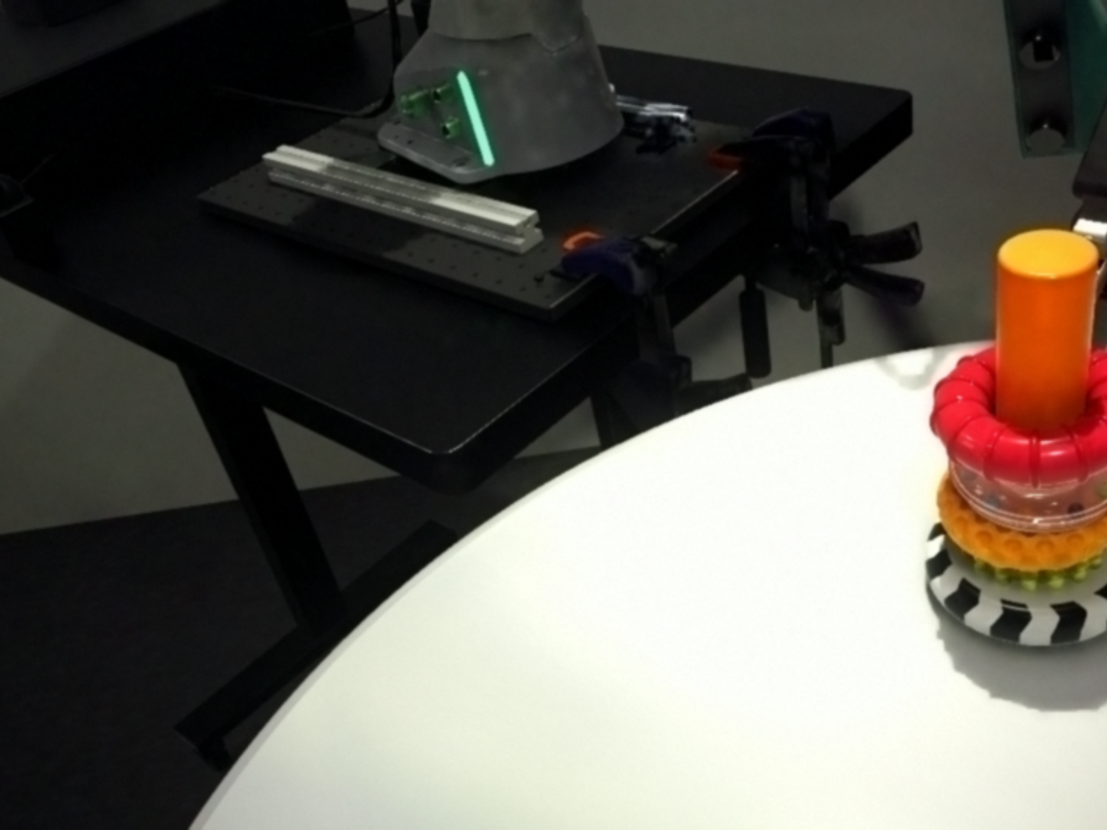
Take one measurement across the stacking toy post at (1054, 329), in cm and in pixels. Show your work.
Actual size ≈ 3.9 cm
Endpoints: (997, 328), (1092, 330)
Size in the image = √((1092 − 997)² + (330 − 328)²) = 95 px
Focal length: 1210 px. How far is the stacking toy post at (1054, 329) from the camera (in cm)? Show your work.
Depth = focal length × actual size / size in the image = 1210 × 3.9 / 95 = 49.7 cm
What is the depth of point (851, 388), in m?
0.77
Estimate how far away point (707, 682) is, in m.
0.60
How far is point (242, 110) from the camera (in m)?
1.34
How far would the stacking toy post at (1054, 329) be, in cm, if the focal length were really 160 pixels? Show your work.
Depth = focal length × actual size / size in the image = 160 × 3.9 / 95 = 6.6 cm
